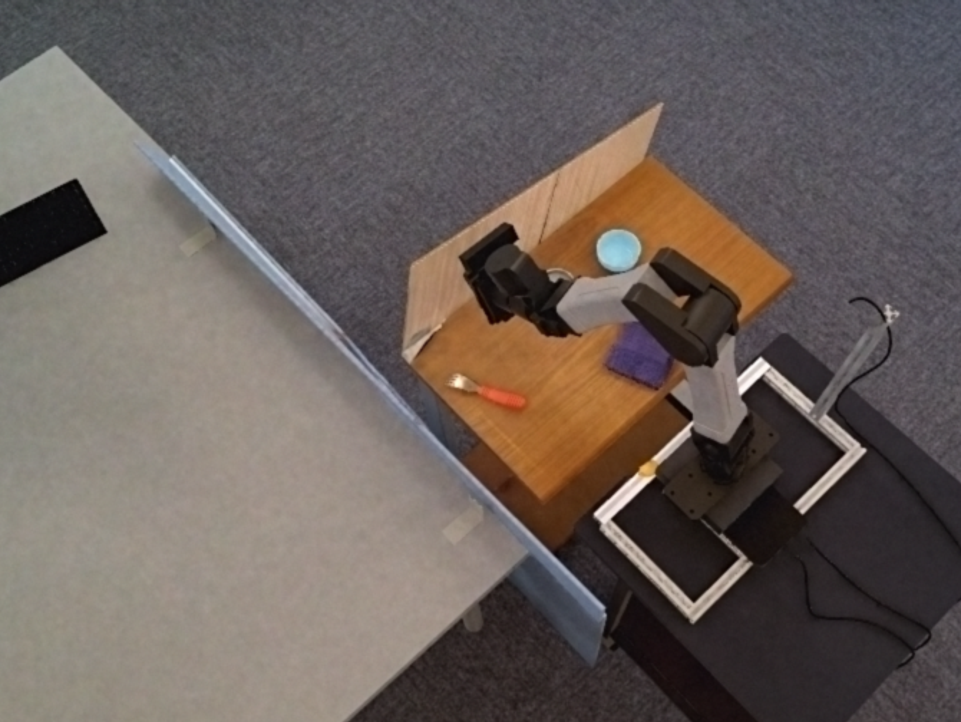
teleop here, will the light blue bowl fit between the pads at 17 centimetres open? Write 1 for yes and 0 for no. 1
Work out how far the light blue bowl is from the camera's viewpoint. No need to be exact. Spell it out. one hundred seventy-one centimetres
